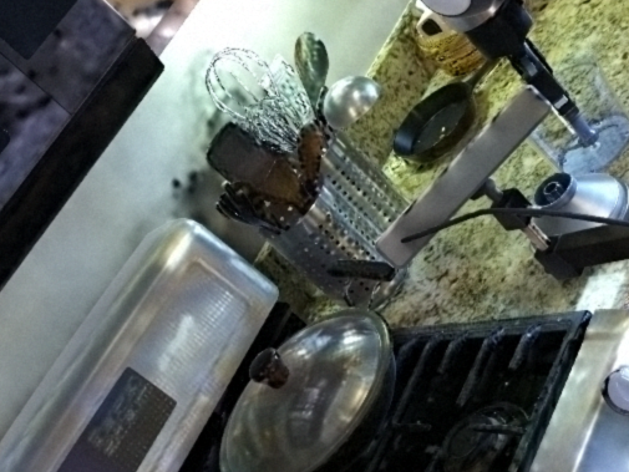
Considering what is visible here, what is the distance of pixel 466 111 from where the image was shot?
5.655 ft

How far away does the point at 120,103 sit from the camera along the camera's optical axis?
3.879 feet

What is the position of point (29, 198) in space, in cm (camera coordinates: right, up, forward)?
(-27.0, 3.5, 110.6)

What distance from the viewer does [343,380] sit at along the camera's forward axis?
1.29 m

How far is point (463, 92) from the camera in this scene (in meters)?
1.80

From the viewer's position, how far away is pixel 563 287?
1319 mm

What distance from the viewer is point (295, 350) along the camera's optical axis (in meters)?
1.39

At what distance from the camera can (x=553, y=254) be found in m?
0.90

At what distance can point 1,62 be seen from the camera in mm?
1102

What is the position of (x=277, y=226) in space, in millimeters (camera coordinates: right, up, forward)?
(-51, 13, 1577)

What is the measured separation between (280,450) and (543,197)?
0.43 metres

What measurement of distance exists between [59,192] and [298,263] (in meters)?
0.49

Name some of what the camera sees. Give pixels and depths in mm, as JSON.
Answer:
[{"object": "serving spoon", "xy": [314, 70], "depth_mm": 1657}, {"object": "pan lid", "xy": [297, 377], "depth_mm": 1338}]
